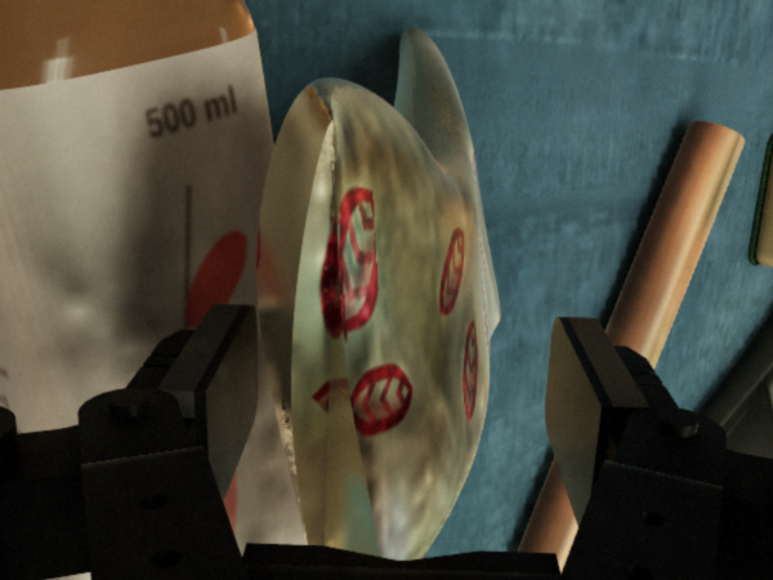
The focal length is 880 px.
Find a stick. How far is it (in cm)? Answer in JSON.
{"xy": [649, 320], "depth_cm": 36.6}
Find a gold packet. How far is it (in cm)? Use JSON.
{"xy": [374, 200], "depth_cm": 12.6}
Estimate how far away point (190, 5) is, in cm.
14.6
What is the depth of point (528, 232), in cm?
32.7
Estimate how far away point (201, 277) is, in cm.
15.9
